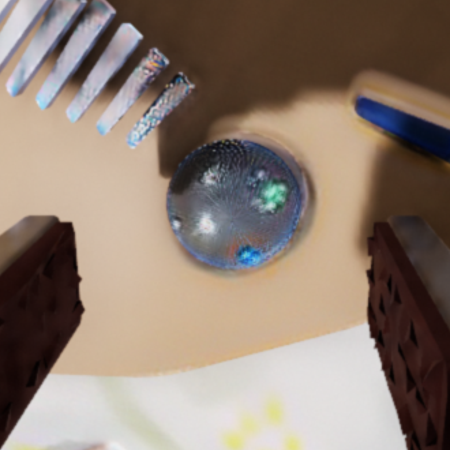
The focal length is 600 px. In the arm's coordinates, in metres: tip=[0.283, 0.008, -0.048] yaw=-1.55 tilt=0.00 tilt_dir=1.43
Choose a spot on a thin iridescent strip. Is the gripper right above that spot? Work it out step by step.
Thin iridescent strip: pixel (158, 109)
Where the gripper would land: (235, 214)
Gap right in the image ≈ -0.016 m
Gap up in the image ≈ 0.019 m
Image right, in the arm's axes = (cos(yaw), sin(yaw)) = (cos(-1.55), sin(-1.55)) = (0.021, -1.000)
Image up, in the arm's axes = (-sin(yaw), cos(yaw)) = (1.000, 0.021)
Move = gap right × image right + gap up × image up = -0.016 × (0.021, -1.000) + 0.019 × (1.000, 0.021) = (0.019, 0.016) m
New position = tip + move = (0.283, 0.008) + (0.019, 0.016) = (0.302, 0.024) m
Distance to move = √(0.019² + 0.016²) = 0.025 m
Lined up (within 0.02 m)? 0.025 ≥ 0.02, so no
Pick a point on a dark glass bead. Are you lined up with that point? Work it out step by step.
Dark glass bead: pixel (224, 190)
Where the gripper would land: (235, 214)
Gap right in the image ≈ -0.002 m
Gap up in the image ≈ 0.004 m
Image right, in the arm's axes = (cos(yaw), sin(yaw)) = (cos(-1.55), sin(-1.55)) = (0.021, -1.000)
Image up, in the arm's axes = (-sin(yaw), cos(yaw)) = (1.000, 0.021)
Move = gap right × image right + gap up × image up = -0.002 × (0.021, -1.000) + 0.004 × (1.000, 0.021) = (0.004, 0.002) m
New position = tip + move = (0.283, 0.008) + (0.004, 0.002) = (0.287, 0.010) m
Distance to move = √(0.004² + 0.002²) = 0.004 m
Lined up (within 0.02 m)? 0.004 < 0.02, so yes
